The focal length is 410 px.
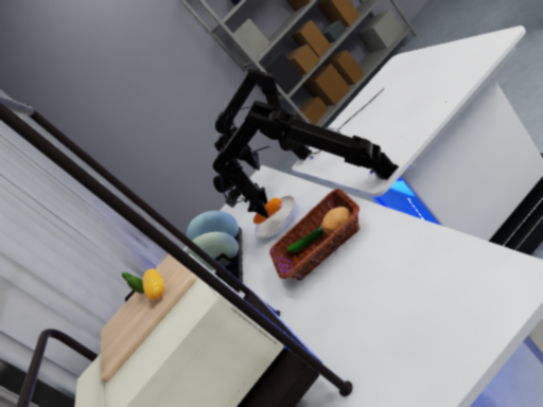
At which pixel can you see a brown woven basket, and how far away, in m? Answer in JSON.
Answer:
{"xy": [286, 268], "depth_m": 1.199}

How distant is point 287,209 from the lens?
1.536m

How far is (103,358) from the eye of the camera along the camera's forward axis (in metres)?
0.890

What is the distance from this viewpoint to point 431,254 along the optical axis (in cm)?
89.3

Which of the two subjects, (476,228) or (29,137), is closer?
(29,137)

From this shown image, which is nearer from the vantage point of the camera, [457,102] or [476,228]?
[457,102]

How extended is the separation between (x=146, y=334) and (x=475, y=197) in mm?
1243

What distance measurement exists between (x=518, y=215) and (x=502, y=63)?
1.998 feet

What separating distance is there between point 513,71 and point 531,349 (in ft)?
7.322

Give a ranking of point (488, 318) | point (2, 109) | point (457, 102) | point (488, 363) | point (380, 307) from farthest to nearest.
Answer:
point (457, 102)
point (380, 307)
point (488, 318)
point (488, 363)
point (2, 109)

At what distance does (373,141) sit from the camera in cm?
145.6

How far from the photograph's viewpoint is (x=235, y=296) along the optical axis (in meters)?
0.683

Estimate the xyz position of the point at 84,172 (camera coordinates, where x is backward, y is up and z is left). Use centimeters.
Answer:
(-57.2, 4.3, 25.9)

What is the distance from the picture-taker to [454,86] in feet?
4.352

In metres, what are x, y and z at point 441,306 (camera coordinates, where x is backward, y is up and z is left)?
(-0.784, -0.196, -0.323)

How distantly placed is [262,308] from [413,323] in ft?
1.154

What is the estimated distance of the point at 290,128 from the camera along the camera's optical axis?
1.194 metres

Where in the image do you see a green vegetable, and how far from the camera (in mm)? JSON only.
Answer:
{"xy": [314, 235], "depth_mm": 1223}

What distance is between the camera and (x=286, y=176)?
178.3cm
